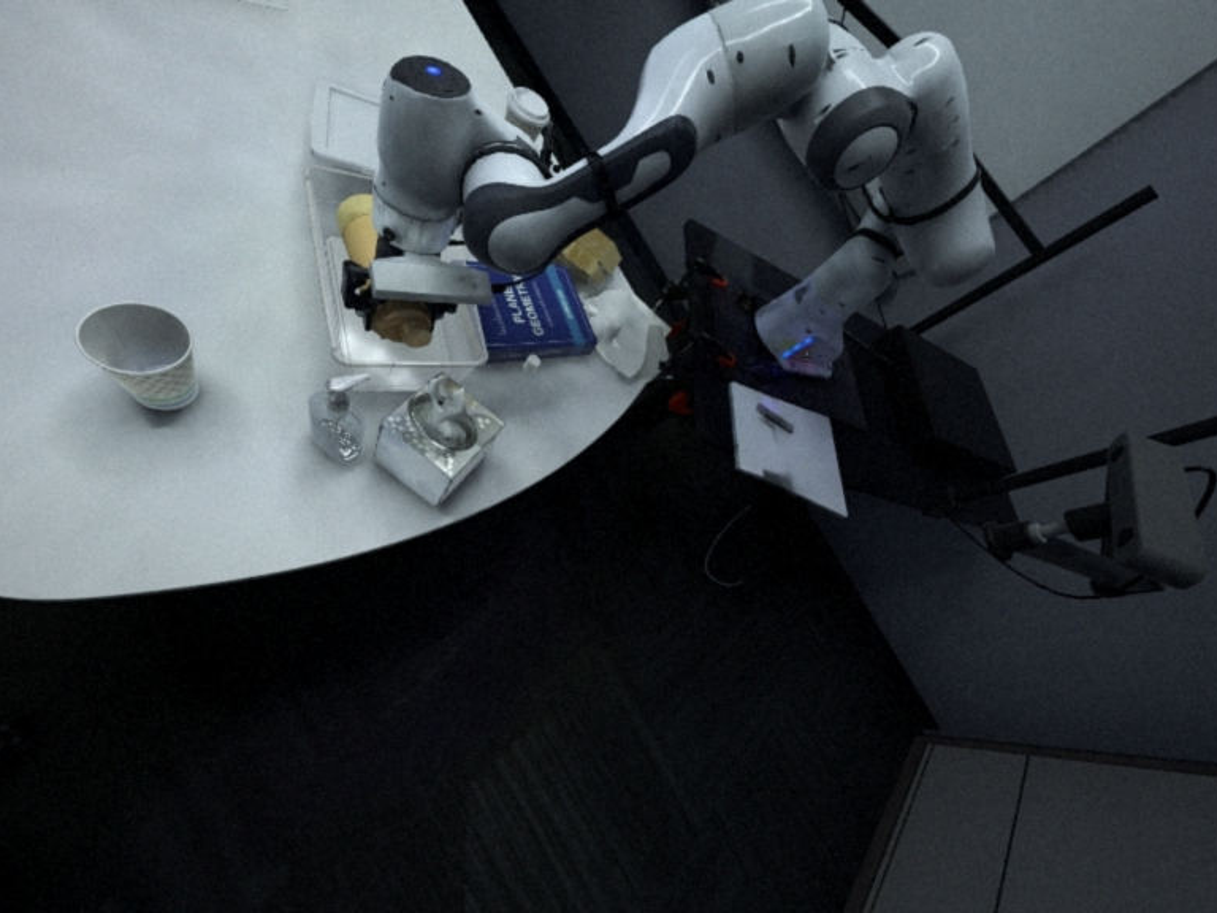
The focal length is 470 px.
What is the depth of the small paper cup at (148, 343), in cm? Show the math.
True size ~ 9.1 cm
Opposite edges: (118, 381), (174, 314)
Size in pixels = sqrt((174 - 118)**2 + (381 - 314)**2) = 87 px
Depth = focal length * true size / size in pixels = 470 * 9.1 / 87 = 49.2 cm
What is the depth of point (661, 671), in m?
1.574
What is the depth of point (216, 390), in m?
0.613
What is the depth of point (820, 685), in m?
1.906
